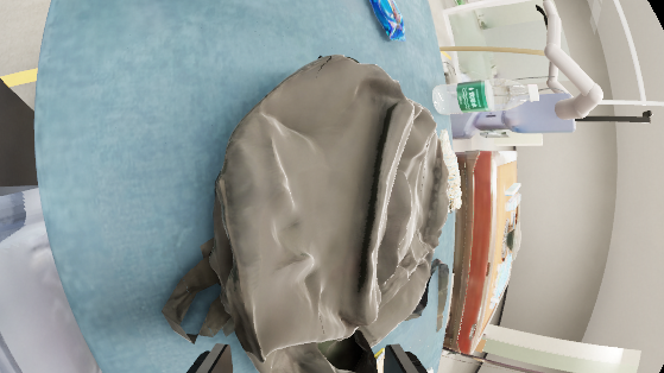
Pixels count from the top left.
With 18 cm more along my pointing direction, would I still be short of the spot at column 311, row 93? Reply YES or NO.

NO

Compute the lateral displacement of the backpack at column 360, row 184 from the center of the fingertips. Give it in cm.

5.0 cm to the right to line up with the backpack at column 360, row 184.

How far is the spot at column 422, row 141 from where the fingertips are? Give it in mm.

It measures 287 mm.

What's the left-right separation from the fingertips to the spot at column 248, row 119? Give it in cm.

It's 4.1 cm to the left.

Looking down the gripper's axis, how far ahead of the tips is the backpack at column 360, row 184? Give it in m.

The backpack at column 360, row 184: 0.125 m.

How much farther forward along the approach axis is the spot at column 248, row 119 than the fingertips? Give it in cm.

Roughly 4.4 cm ahead of the tips.

